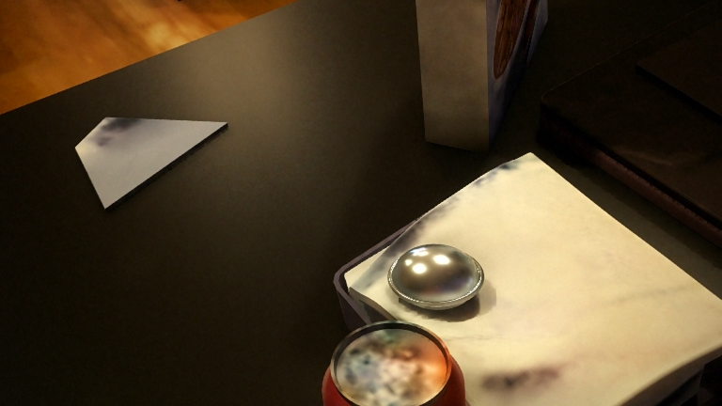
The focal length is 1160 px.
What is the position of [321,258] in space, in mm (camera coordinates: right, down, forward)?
(-26, 36, 749)

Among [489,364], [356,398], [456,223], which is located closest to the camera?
[356,398]

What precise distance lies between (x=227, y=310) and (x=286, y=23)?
323mm

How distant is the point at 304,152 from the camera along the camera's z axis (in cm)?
83.1

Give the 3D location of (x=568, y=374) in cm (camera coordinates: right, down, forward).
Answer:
(10.1, 8.4, 56.6)

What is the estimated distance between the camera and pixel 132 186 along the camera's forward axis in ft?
2.656

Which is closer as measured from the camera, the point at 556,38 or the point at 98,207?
the point at 98,207

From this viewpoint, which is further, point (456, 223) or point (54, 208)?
point (54, 208)

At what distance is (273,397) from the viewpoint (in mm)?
666

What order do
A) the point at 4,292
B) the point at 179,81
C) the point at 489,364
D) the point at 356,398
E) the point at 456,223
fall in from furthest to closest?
the point at 179,81, the point at 4,292, the point at 456,223, the point at 489,364, the point at 356,398

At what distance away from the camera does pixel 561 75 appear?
0.879 m

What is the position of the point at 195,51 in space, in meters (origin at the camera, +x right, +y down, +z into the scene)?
(-0.134, -0.123, 0.939)

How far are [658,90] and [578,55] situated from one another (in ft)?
0.318

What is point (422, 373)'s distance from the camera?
0.523 metres

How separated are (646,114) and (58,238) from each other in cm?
40.9

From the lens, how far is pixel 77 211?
2.626 feet

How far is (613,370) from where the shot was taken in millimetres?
562

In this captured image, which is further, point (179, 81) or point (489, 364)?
point (179, 81)

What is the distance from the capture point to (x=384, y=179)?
2.636 ft

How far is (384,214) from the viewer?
776 millimetres

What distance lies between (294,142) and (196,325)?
0.601ft

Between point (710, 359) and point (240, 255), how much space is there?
1.035ft

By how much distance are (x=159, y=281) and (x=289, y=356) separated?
111 mm
